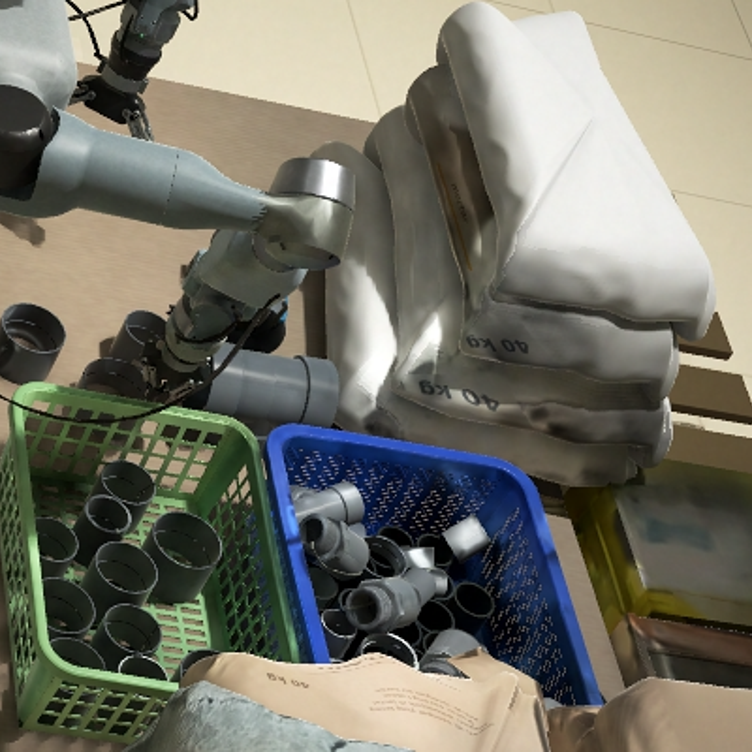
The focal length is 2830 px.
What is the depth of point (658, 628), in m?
3.776
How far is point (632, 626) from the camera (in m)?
3.760
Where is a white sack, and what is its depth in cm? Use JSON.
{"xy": [525, 115], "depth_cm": 370.7}
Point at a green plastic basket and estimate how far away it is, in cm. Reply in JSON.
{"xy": [42, 672], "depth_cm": 325.0}
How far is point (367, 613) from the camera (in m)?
3.468
